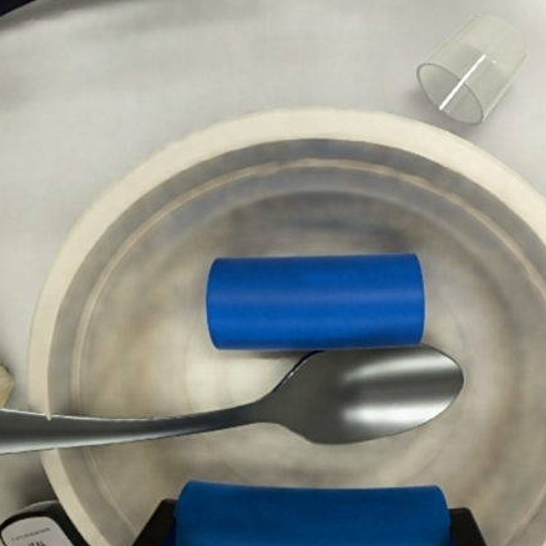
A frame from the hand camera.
I'd like to know which is nearer the camera: the clear cylinder at (479, 51) or the silver spoon at (419, 377). the clear cylinder
Is the spot at pixel (345, 402) or the blue cylinder at (269, 527) the nearer one? the blue cylinder at (269, 527)
How much distance separates the camera from the spot at pixel (283, 35)? 0.153 metres
